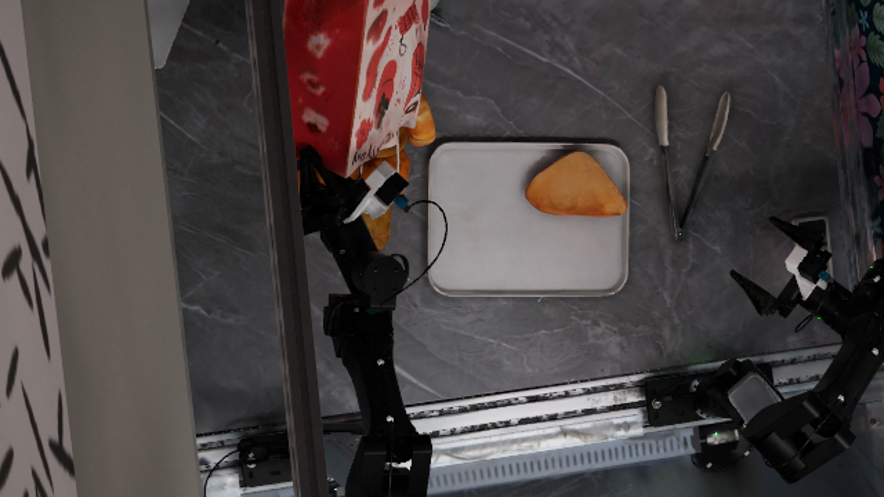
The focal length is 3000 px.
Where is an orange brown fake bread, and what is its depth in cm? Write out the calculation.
Position in the image: (572, 188)
Endpoints: (552, 214), (606, 174)
Apparent size = sqrt((606 - 552)**2 + (214 - 174)**2) = 67 px
Physical size ~ 9.7 cm
Distance = focal length * physical size / apparent size = 3000 * 9.7 / 67 = 434.3 cm
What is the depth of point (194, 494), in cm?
329.0
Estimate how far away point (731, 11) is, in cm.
440.2
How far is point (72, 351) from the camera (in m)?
3.897
